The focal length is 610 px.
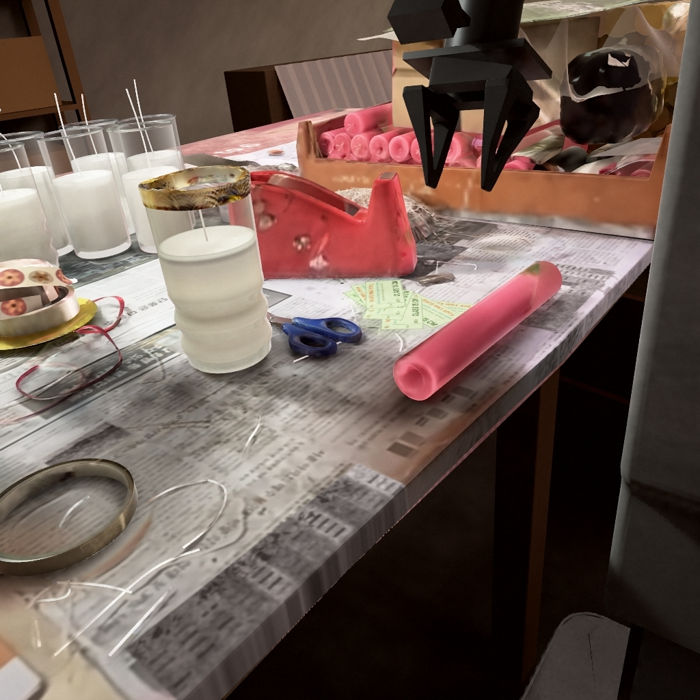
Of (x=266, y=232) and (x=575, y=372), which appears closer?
(x=266, y=232)

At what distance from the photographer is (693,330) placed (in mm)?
297

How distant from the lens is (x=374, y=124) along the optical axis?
922 millimetres

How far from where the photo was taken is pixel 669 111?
2.817ft

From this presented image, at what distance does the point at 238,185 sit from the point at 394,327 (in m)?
0.18

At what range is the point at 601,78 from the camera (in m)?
0.73

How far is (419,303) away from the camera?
0.58 m

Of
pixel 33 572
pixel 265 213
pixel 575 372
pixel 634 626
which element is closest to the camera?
pixel 33 572

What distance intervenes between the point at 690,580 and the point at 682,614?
30mm

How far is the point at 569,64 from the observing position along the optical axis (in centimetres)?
77.6

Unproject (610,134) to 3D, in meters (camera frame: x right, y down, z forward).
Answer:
(0.326, -0.270, 0.764)

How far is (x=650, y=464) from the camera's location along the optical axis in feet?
1.12

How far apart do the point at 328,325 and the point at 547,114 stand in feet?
1.65

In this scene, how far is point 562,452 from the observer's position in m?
1.43

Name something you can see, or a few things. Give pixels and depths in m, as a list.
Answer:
- white candle [90, 211]: 0.775 m
- red tape dispenser [333, 240]: 0.646 m
- dark plastic packet [601, 114]: 0.747 m
- sticker roll [33, 283]: 0.562 m
- glass candle [193, 223]: 0.434 m

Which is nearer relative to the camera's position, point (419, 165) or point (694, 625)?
point (694, 625)

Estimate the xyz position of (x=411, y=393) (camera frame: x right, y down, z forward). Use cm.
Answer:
(4.4, 3.1, 44.0)

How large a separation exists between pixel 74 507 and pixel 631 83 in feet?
2.45
